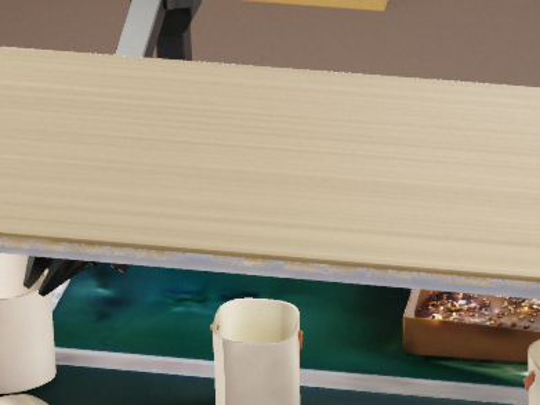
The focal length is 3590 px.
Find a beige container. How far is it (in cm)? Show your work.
Location: (264, 397)
Edges: (215, 367), (299, 367)
Size in the image = 299 - 215 = 84 px
Actual size ≈ 10.5 cm
Distance from the camera = focal length * actual size / size in the image = 3590 * 10.5 / 84 = 448.8 cm
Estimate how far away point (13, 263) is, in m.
4.560
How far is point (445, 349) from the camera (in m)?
4.613
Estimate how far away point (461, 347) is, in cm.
460.9
